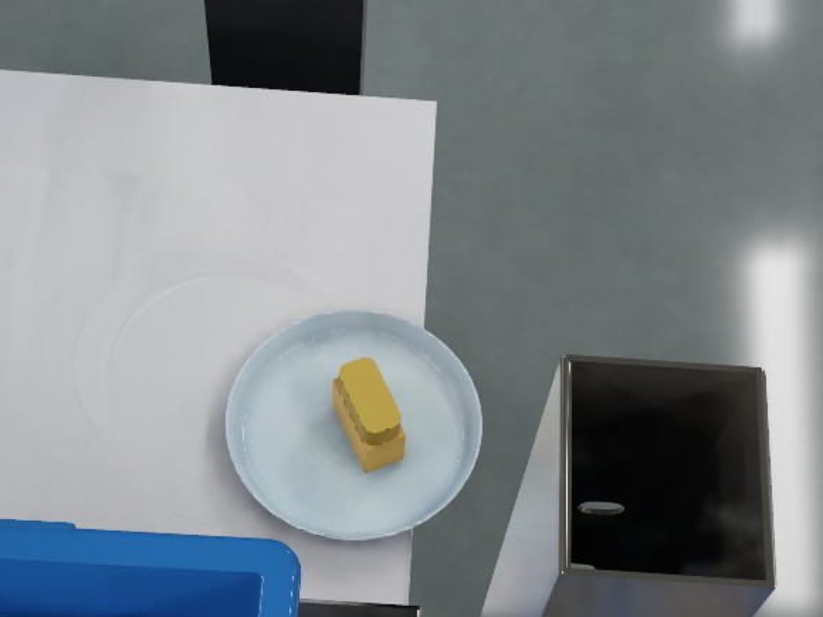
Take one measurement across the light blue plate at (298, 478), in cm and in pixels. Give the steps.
Physical size ≈ 18.5 cm
Opposite edges: (225, 424), (482, 424)
Size in the image = 482 - 225 = 257 px
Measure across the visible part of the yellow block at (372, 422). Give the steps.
Physical size ≈ 8.2 cm
Opposite edges: (345, 363), (391, 463)
Size in the image = √((391 - 345)² + (463 - 363)²) = 110 px
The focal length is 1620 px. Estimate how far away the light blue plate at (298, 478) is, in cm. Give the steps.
Distance = focal length × physical size / size in the image = 1620 × 18.5 / 257 = 116.6 cm
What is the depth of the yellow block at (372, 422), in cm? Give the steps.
Distance = focal length × physical size / size in the image = 1620 × 8.2 / 110 = 120.8 cm
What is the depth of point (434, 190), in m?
2.17
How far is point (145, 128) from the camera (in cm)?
129.9
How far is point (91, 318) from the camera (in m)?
1.22
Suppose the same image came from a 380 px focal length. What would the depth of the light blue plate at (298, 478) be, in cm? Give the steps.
Distance = focal length × physical size / size in the image = 380 × 18.5 / 257 = 27.4 cm
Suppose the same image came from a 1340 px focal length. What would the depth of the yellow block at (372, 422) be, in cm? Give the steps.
Distance = focal length × physical size / size in the image = 1340 × 8.2 / 110 = 99.9 cm
